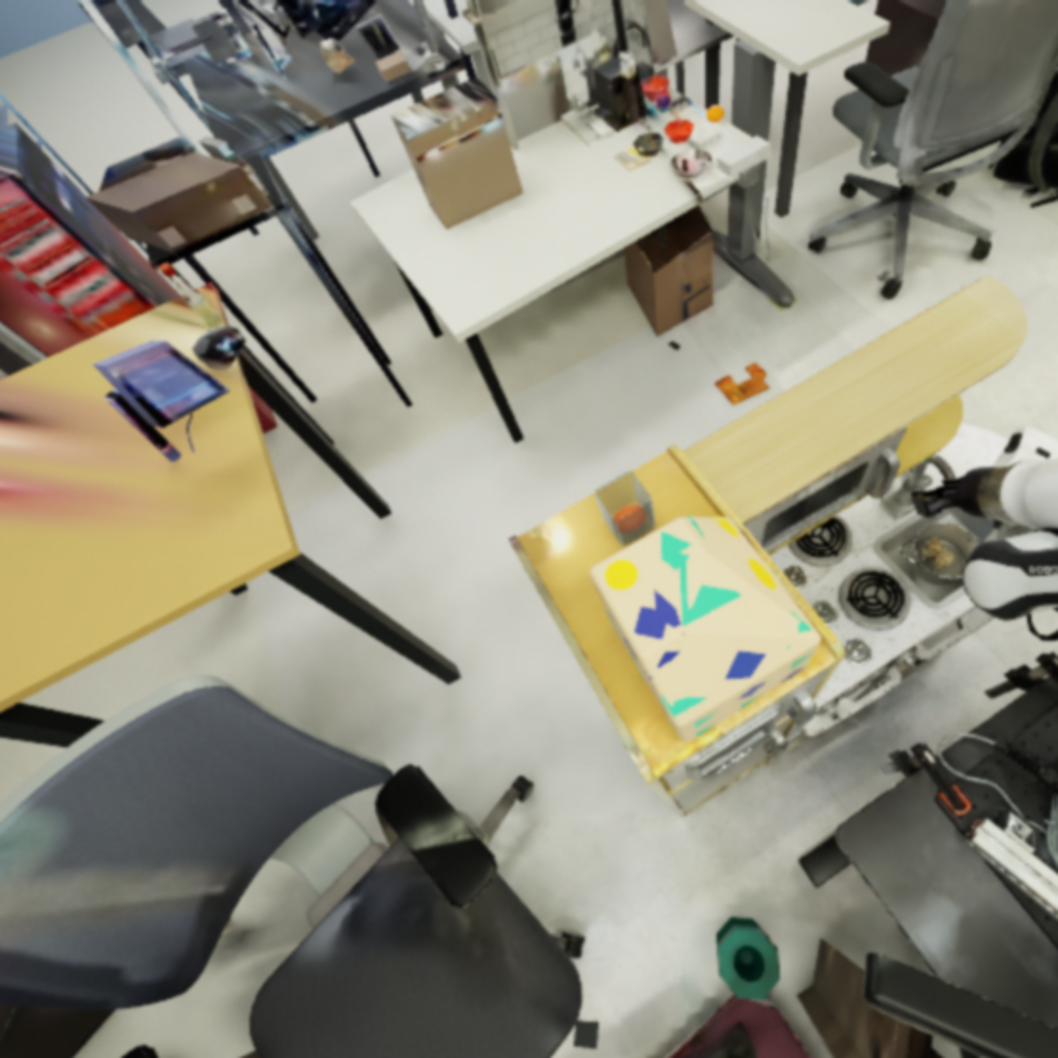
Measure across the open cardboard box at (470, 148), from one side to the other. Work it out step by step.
Physical size ≈ 30.7 cm
Edge pixels: (415, 173), (507, 133)
Size in the image = √((507 − 415)² + (173 − 133)²) = 100 px
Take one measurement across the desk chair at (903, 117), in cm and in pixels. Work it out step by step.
Physical size ≈ 57.2 cm
Edge pixels: (846, 95), (1003, 156)
Size in the image = √((1003 − 846)² + (156 − 95)²) = 168 px
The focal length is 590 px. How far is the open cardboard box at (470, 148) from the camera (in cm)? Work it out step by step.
Depth = focal length × physical size ÷ size in the image = 590 × 30.7 ÷ 100 = 181.1 cm
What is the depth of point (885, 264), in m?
2.370
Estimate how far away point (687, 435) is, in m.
2.131
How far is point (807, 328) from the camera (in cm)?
227.6
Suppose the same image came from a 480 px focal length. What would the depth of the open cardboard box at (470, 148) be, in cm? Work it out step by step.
Depth = focal length × physical size ÷ size in the image = 480 × 30.7 ÷ 100 = 147.4 cm
